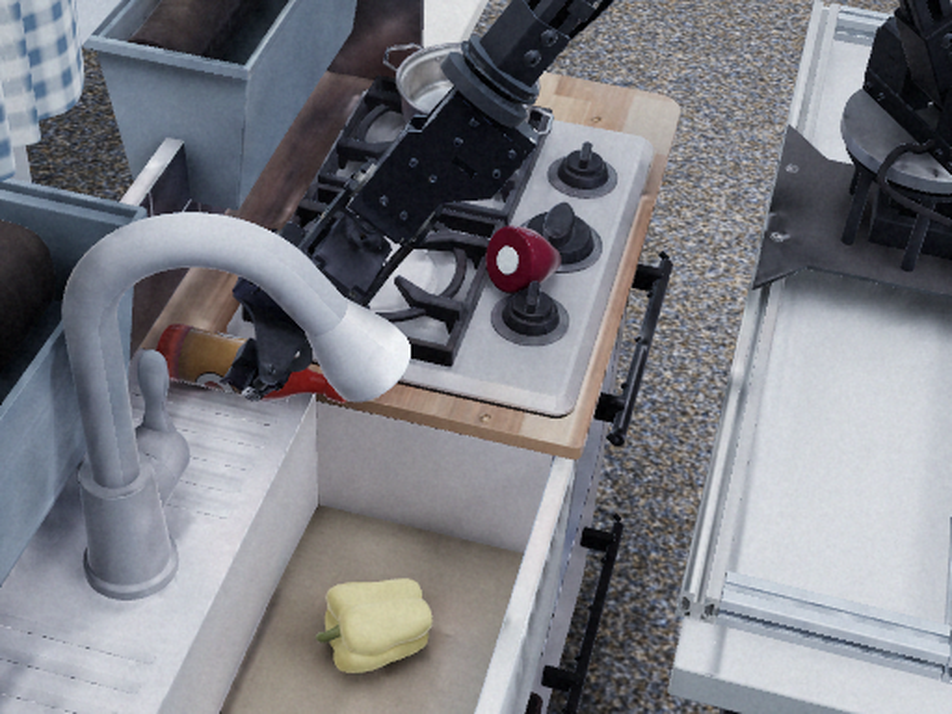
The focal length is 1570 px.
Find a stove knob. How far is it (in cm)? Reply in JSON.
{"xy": [523, 318], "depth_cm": 95.4}
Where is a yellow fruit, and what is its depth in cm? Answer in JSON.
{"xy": [372, 614], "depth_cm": 87.3}
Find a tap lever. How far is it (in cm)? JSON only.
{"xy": [166, 445], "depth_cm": 81.2}
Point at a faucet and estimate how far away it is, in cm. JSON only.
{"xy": [356, 370], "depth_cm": 70.9}
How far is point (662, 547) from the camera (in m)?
1.55
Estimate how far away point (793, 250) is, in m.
0.93
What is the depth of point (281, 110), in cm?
101.0
